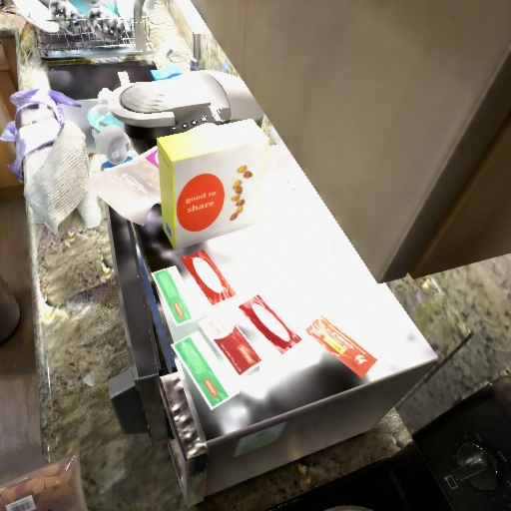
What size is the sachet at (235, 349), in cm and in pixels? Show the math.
Actual size ≈ 8.6 cm
Endpoints: (210, 315), (251, 370)
Size in pixels = √((251 - 210)² + (370 - 315)²) = 69 px
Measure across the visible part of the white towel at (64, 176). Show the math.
Actual size ≈ 16.1 cm
Endpoints: (25, 186), (93, 170)
Size in pixels = √((93 - 25)² + (186 - 170)²) = 70 px
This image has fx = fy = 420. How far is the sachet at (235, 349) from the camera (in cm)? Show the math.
Distance from the camera = focal length · actual size / size in pixels = 420 · 8.6 / 69 = 52.3 cm
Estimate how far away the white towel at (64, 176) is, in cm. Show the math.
Distance from the camera = focal length · actual size / size in pixels = 420 · 16.1 / 70 = 96.6 cm
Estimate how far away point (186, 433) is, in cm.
44.0
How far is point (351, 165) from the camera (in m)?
0.223
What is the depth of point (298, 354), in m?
0.512
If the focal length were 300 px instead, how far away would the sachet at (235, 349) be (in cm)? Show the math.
Distance from the camera = focal length · actual size / size in pixels = 300 · 8.6 / 69 = 37.4 cm
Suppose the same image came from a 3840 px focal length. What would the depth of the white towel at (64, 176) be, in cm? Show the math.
Distance from the camera = focal length · actual size / size in pixels = 3840 · 16.1 / 70 = 883.2 cm
